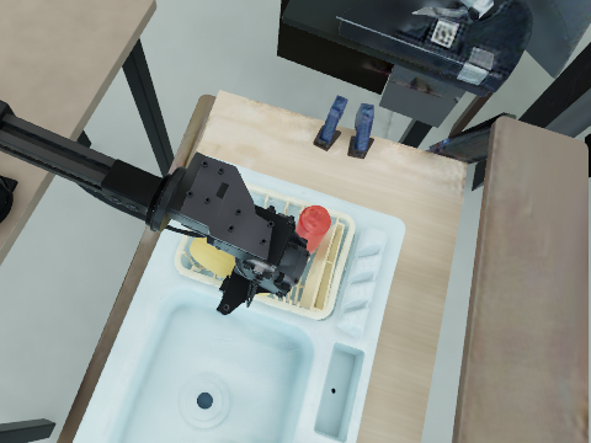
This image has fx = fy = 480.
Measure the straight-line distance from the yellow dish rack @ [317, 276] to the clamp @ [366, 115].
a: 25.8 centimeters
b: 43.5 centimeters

a

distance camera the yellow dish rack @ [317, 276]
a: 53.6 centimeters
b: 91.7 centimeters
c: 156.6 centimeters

a

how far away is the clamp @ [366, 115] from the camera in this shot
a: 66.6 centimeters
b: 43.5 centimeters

a

